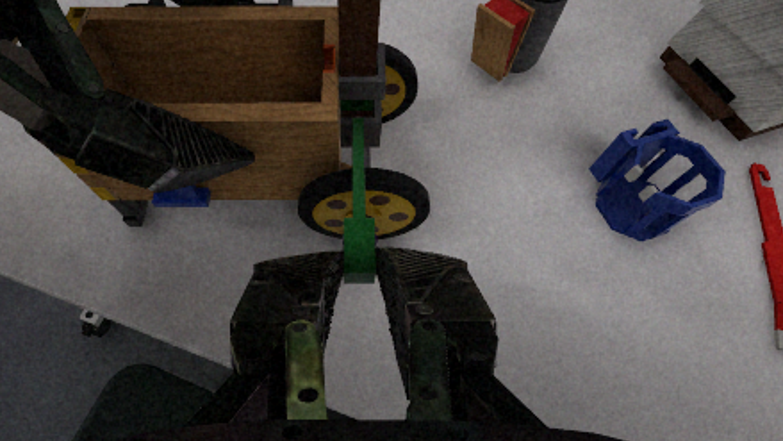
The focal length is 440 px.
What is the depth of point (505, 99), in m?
0.36
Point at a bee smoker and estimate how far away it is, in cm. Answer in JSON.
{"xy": [498, 27], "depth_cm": 31.2}
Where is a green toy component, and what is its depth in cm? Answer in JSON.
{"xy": [355, 268], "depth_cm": 18.5}
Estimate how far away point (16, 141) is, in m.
0.34
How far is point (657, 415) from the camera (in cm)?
24.8
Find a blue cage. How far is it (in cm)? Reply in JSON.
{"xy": [616, 175], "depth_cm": 29.2}
